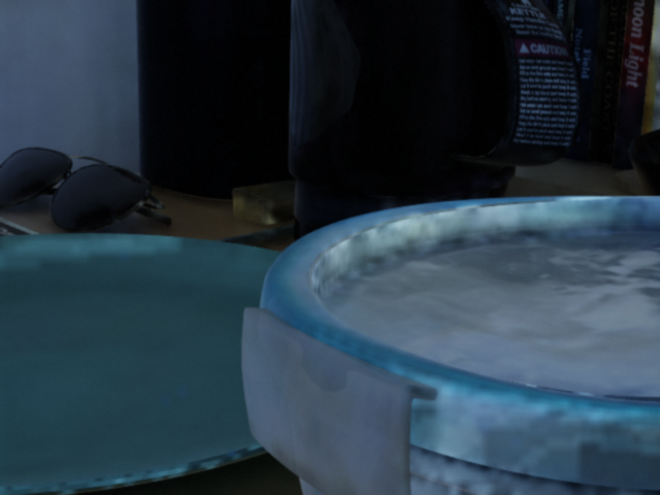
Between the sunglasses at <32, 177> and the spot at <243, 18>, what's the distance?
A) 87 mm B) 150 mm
B)
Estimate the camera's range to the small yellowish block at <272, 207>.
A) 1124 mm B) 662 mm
B)
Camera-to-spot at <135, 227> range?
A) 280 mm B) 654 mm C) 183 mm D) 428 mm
B)
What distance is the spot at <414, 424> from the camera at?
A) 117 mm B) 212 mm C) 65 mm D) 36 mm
B)
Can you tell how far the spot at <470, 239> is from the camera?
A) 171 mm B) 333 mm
B)
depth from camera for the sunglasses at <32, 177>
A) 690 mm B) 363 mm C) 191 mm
A)
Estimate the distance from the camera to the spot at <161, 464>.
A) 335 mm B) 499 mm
A)
